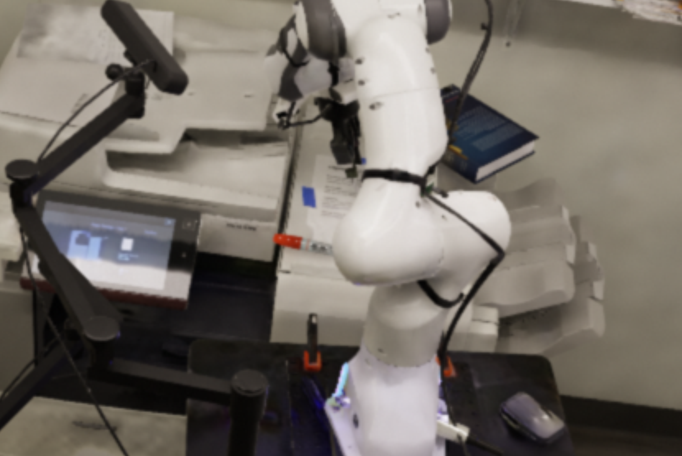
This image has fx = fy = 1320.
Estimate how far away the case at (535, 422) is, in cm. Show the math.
Actual size ~ 10.0 cm
Edge pixels: (506, 400), (556, 438)
Size in pixels = sqrt((556 - 506)**2 + (438 - 400)**2) = 63 px
Distance = focal length * actual size / size in pixels = 1320 * 10.0 / 63 = 209.5 cm
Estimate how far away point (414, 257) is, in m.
1.732
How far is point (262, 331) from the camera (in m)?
2.431
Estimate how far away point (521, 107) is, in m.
2.964
